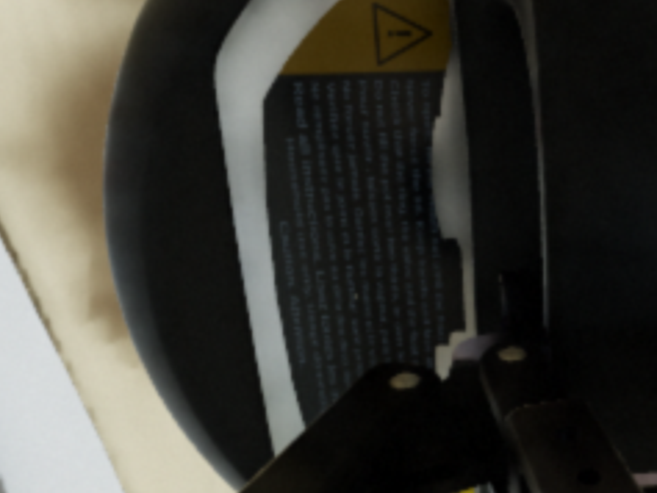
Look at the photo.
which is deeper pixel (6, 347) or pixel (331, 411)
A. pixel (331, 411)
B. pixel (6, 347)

B

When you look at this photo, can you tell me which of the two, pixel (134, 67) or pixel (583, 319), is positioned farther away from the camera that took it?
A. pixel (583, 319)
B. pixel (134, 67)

B

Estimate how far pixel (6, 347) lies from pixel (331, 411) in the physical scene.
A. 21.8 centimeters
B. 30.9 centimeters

A

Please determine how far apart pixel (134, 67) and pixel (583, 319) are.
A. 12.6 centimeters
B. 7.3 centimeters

A

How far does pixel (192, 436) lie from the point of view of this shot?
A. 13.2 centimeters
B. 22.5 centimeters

B

